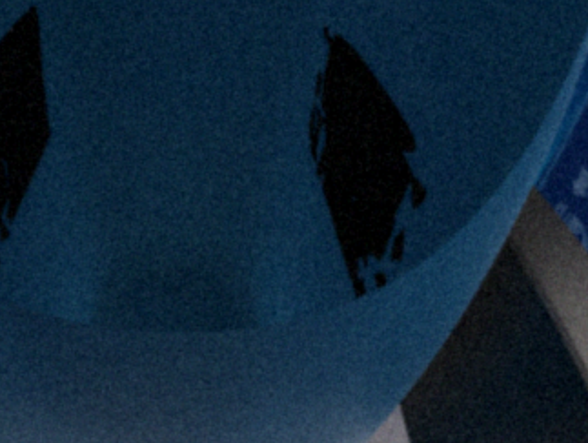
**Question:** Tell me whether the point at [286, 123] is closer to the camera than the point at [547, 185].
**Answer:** yes

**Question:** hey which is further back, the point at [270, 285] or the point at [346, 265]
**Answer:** the point at [270, 285]

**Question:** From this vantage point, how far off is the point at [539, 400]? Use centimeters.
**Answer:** around 3.1cm

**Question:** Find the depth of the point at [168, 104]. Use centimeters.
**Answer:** around 10.9cm

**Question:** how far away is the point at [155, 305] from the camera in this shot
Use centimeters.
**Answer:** around 14.1cm

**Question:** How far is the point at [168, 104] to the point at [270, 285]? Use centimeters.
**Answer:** around 4.8cm

